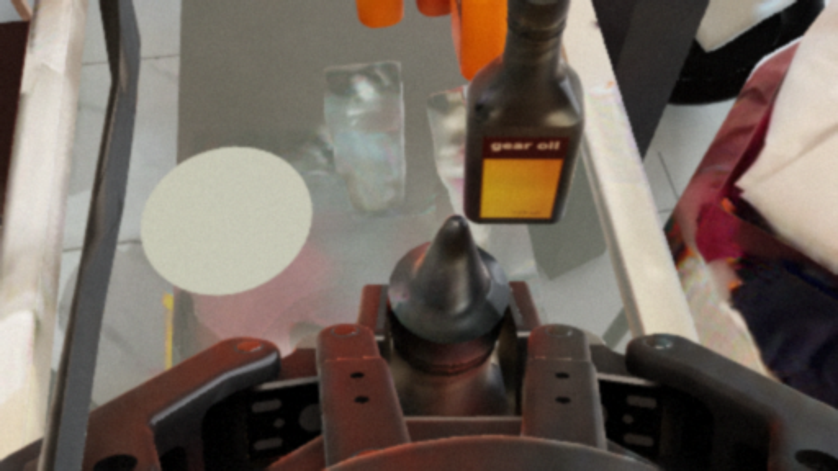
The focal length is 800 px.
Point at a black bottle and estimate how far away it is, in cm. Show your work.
Pixel: (537, 112)
Opposite edges: (464, 112), (585, 112)
Span in the image = 585 - 464 = 121 px
Actual span ≈ 5.7 cm
Distance from the camera = focal length · actual span / span in the image = 800 · 5.7 / 121 = 37.7 cm
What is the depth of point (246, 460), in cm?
15.3
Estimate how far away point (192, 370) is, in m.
0.14
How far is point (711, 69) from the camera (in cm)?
170.5
